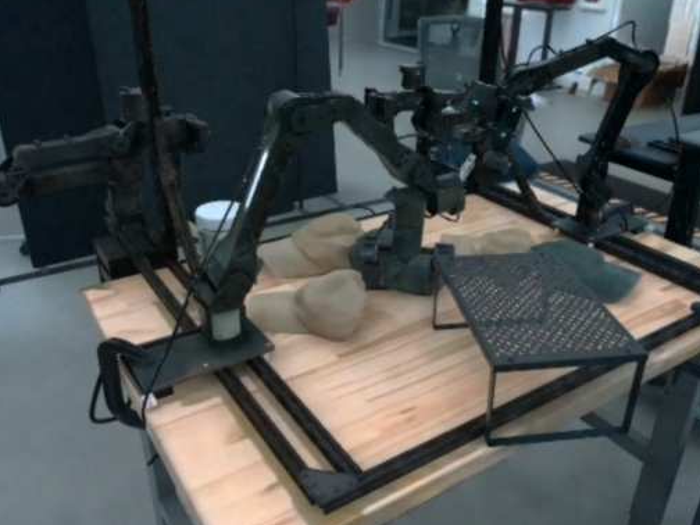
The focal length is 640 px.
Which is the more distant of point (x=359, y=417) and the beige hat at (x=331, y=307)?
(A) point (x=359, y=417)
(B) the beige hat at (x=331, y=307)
(B)
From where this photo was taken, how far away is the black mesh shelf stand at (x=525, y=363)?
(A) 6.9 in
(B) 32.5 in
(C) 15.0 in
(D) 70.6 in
(B)
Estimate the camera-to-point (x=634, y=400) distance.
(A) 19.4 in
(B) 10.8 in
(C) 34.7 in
(C)
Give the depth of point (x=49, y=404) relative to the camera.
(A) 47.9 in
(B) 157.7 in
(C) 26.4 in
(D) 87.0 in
(D)
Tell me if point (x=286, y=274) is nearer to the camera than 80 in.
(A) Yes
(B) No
(A)
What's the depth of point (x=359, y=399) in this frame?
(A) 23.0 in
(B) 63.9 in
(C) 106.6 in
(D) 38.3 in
(D)
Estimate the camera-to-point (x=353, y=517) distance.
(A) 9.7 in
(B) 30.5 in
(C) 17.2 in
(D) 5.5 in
(B)
